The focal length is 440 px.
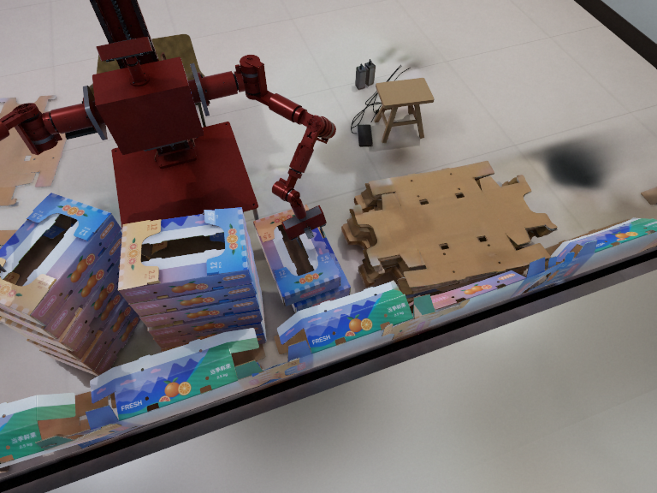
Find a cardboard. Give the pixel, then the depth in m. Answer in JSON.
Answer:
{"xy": [399, 222], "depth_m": 1.972}

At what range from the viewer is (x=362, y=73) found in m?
2.606

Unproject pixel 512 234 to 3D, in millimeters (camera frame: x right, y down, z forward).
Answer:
(799, -50, 1918)

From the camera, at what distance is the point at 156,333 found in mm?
1597

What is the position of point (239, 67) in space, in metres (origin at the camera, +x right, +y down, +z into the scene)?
(-0.317, -0.642, 1.586)

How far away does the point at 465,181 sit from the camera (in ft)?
6.929

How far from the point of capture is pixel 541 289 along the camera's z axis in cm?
185.0

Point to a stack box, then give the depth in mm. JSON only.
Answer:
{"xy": [61, 323], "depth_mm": 1441}

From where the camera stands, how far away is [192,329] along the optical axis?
63.97 inches

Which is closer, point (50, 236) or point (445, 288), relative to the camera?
point (50, 236)

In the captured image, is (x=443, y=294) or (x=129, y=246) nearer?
(x=129, y=246)

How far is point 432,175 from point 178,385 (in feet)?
4.726

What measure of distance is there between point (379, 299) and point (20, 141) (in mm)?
2206

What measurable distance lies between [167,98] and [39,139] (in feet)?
1.488

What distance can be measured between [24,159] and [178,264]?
1.612 m

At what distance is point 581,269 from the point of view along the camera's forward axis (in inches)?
75.74

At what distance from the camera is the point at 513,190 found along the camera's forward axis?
6.733 feet

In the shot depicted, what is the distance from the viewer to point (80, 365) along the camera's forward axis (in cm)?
168.9
